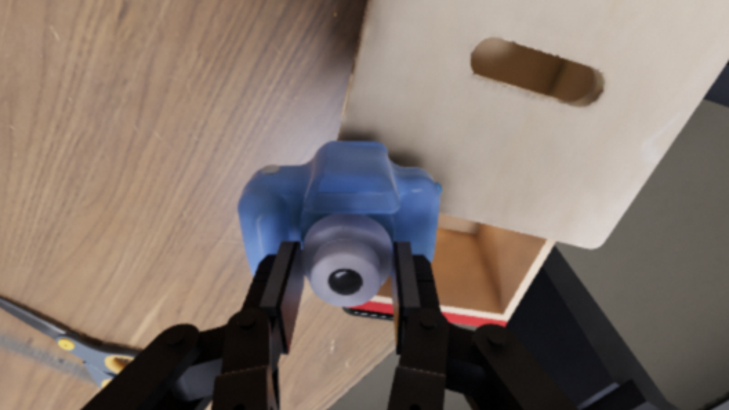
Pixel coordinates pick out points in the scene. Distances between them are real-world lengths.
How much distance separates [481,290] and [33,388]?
492 millimetres

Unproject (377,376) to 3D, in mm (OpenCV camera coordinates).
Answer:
(57, 752, 1724)

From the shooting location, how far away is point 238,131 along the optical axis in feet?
0.970

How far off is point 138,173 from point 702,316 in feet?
6.617

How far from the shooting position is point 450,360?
4.30 inches

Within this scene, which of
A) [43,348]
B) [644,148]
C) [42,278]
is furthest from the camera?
[43,348]

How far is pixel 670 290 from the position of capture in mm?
1487

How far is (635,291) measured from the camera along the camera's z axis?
4.891 feet

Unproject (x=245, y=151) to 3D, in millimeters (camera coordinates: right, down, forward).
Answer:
(-90, -40, 303)

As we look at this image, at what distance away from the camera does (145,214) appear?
330mm

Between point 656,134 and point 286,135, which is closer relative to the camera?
point 656,134

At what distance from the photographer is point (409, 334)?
0.110 meters

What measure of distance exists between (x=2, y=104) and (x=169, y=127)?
0.114 meters

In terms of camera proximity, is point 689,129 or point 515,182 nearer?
point 515,182

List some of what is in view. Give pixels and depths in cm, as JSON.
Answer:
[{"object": "scissors", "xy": [97, 356], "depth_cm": 39.5}]

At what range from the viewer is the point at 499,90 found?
170mm

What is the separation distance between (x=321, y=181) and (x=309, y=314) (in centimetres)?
26.7

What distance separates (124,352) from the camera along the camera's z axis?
39.7 cm
